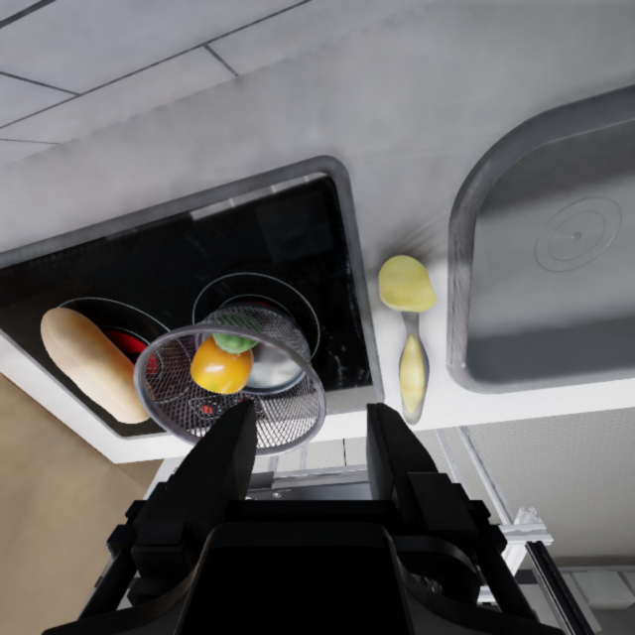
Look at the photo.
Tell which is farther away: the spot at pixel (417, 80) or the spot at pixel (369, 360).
The spot at pixel (369, 360)
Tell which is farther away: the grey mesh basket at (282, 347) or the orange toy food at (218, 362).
The orange toy food
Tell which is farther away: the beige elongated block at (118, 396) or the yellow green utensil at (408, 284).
The beige elongated block
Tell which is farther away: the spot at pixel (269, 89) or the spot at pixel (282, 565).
The spot at pixel (269, 89)
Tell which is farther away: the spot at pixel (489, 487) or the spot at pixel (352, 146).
The spot at pixel (489, 487)
